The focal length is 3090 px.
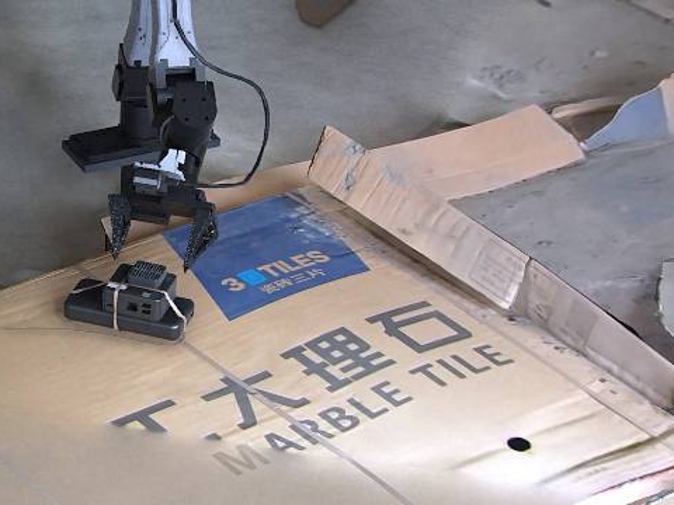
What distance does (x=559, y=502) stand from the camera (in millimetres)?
3651

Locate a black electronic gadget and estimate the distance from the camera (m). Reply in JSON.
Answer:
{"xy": [131, 299], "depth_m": 3.890}

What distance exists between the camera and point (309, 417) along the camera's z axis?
12.418ft

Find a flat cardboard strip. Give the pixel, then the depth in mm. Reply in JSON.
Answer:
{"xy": [527, 149], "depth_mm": 4583}

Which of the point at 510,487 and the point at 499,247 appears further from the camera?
the point at 499,247

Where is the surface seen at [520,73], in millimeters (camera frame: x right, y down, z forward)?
(288, -282, 4857)

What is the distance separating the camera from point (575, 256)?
4375 mm

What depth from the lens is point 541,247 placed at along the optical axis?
172.80 inches

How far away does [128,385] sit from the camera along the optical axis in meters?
3.823

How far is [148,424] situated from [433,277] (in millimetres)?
525

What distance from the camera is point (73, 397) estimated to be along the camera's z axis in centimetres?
378.9

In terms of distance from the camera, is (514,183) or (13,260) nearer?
(13,260)

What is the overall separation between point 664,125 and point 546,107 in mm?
194

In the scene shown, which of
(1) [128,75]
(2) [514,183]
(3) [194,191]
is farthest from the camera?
(2) [514,183]

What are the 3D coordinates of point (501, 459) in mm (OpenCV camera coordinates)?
(199, 249, 3718)

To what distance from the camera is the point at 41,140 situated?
14.956 feet

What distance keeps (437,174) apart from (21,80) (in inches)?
26.95

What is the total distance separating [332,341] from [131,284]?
0.265 metres

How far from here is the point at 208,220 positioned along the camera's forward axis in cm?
394.7
